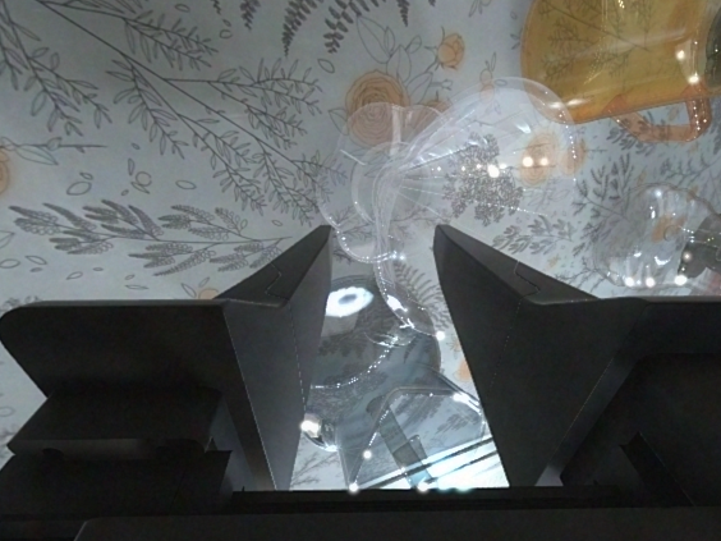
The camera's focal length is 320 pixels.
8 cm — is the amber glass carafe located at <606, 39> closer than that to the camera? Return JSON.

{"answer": false}

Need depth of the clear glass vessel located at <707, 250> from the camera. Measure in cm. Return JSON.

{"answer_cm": 25.4}

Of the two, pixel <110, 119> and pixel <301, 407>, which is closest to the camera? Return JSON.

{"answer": "pixel <301, 407>"}

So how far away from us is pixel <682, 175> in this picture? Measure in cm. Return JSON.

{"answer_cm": 34.5}

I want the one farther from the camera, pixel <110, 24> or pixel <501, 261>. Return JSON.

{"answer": "pixel <110, 24>"}

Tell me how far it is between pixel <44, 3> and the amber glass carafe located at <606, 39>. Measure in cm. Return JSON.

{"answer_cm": 23.9}

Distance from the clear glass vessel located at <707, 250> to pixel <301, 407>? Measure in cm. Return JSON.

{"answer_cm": 34.6}

